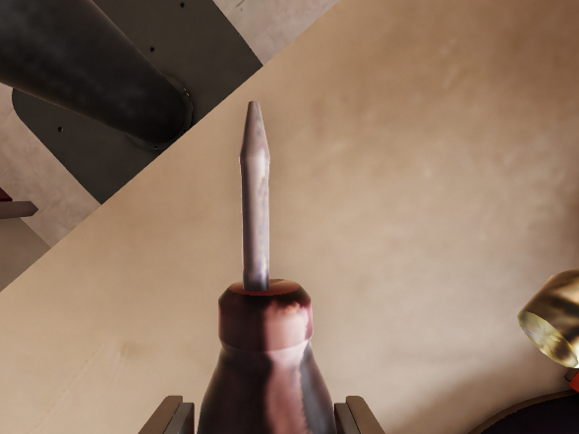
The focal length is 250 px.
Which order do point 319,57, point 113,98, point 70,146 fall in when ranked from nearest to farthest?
point 319,57
point 113,98
point 70,146

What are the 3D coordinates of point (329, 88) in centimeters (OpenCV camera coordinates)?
(1.3, -4.4, 9.2)

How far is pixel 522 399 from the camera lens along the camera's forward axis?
0.109m

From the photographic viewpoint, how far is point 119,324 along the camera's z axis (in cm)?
9.4

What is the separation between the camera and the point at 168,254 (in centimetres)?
9.3

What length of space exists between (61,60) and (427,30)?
0.393 m

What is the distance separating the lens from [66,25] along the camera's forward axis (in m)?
0.282

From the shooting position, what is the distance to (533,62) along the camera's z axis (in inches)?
3.80

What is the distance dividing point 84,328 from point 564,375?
203mm

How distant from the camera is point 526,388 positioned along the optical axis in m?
0.109

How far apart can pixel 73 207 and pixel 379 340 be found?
1.369 metres

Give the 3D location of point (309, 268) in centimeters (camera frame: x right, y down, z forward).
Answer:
(0.7, 2.1, 9.7)

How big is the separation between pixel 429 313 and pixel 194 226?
100mm

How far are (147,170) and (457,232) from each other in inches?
4.70

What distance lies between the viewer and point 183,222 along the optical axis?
0.092 m

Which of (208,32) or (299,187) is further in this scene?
(208,32)

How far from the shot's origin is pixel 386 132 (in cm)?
9.5

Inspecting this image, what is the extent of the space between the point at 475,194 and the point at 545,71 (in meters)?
0.046

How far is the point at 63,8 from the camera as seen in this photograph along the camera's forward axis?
0.276 m

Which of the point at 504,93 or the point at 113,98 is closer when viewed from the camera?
the point at 504,93

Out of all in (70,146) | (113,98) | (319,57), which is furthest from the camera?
(70,146)

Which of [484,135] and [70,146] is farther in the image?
[70,146]

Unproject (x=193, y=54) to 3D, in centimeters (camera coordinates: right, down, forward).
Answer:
(-25.1, -40.5, 65.3)
